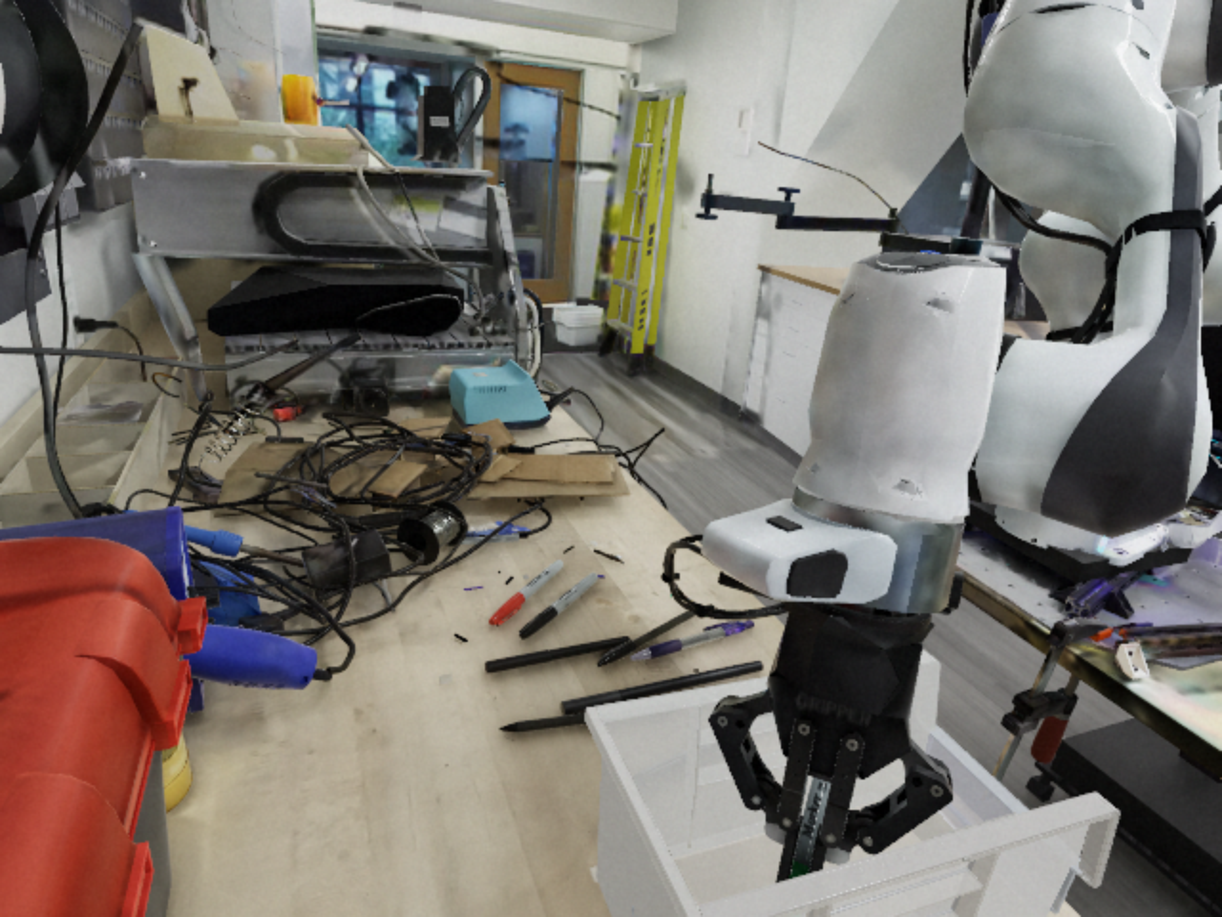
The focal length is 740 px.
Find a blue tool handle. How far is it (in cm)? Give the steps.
Position in the image: (268, 656)
Endpoints: (254, 687), (262, 632)
Size in the image = sqrt((262 - 254)**2 + (687 - 632)**2) = 56 px
True size ~ 4.2 cm
Distance = focal length * true size / size in the image = 740 * 4.2 / 56 = 55.5 cm
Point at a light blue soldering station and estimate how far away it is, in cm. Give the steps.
Position in the image: (510, 404)
Endpoints: (450, 395), (568, 395)
Size in the image = 568 - 450 = 118 px
True size ~ 19.4 cm
Distance = focal length * true size / size in the image = 740 * 19.4 / 118 = 121.7 cm
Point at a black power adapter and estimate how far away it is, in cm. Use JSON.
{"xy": [327, 556], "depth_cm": 73.3}
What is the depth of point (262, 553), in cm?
75.2
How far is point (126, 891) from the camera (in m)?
0.250
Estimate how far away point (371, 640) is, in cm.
67.5
